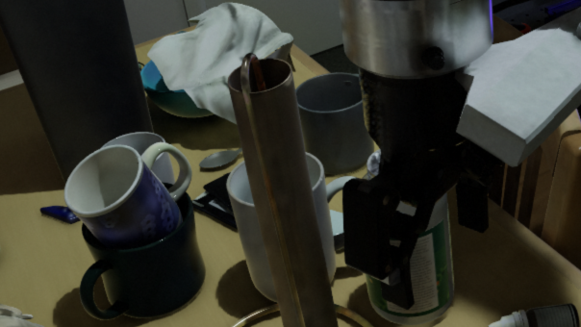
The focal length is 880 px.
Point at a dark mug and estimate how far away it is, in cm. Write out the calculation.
Position in the image: (147, 282)
Endpoints: (85, 272), (200, 248)
Apparent size = √((200 − 85)² + (272 − 248)²) = 117 px
Physical size ≈ 11.4 cm
Depth = focal length × physical size / apparent size = 880 × 11.4 / 117 = 85.7 cm
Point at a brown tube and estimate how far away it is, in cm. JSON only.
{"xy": [293, 205], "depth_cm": 64.8}
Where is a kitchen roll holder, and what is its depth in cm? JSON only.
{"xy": [290, 281], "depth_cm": 68.2}
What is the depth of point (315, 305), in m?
0.701
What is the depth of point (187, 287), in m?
0.845
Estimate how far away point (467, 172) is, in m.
0.585
